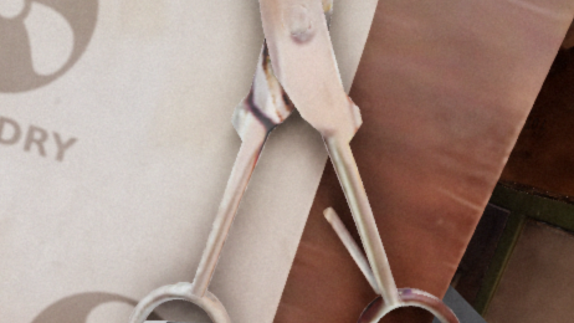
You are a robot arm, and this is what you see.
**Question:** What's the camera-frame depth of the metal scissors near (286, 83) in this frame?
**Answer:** 80 mm

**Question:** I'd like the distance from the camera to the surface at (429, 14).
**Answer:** 87 mm

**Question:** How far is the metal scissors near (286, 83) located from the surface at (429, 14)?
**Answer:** 37 mm

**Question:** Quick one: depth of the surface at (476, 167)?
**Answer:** 89 mm

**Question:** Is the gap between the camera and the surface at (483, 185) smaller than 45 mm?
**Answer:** no

